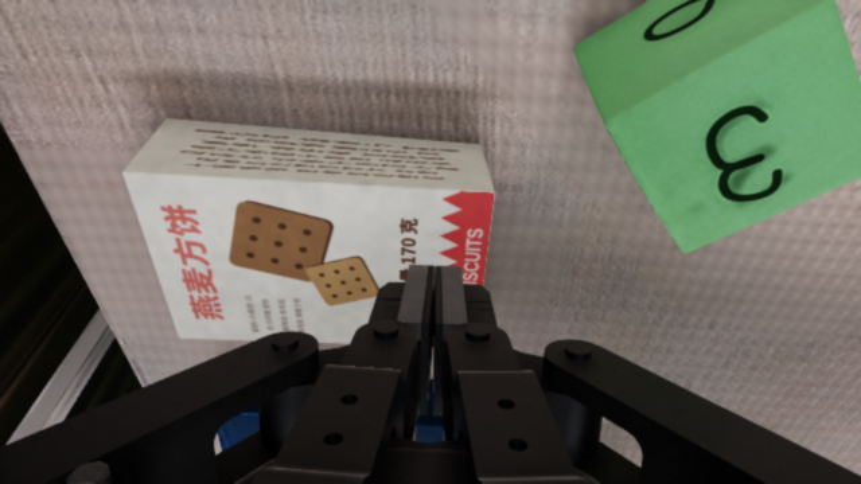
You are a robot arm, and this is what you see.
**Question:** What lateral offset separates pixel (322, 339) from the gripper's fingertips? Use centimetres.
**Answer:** Around 5.7 centimetres to the left.

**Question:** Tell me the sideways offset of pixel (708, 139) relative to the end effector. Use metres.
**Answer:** That's 0.088 metres to the right.

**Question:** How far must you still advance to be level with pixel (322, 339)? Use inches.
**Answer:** Around 4.8 inches forward.

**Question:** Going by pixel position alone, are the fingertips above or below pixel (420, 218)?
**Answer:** The fingertips appear below pixel (420, 218) in the image.

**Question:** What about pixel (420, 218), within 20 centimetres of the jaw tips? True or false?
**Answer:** true

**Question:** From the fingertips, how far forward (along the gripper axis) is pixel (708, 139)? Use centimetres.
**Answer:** Roughly 5.7 centimetres.

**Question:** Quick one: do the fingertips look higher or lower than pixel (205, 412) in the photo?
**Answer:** In the photo, the fingertips appear higher than pixel (205, 412).

